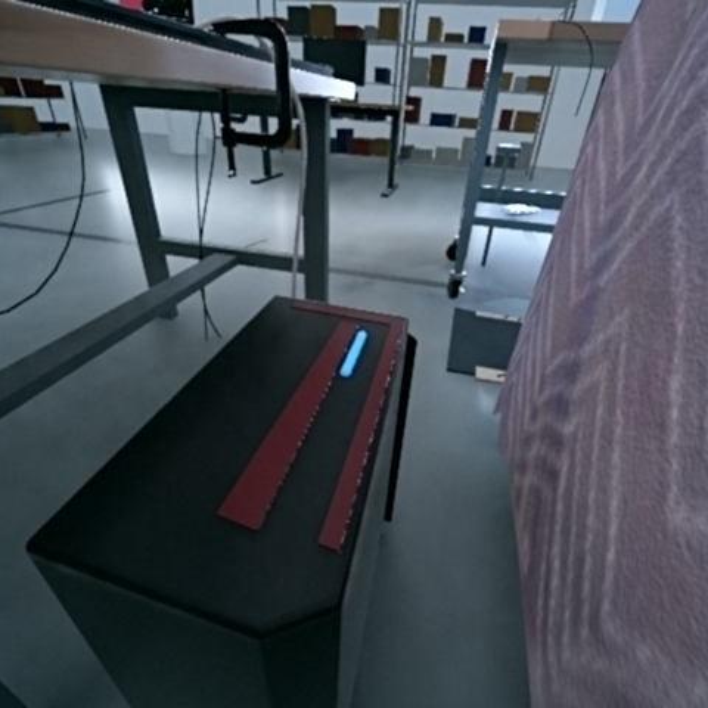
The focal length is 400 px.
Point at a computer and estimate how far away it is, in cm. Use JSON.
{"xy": [276, 508], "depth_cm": 27.9}
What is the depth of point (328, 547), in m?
0.255
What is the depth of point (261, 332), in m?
0.487
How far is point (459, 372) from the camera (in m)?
1.273
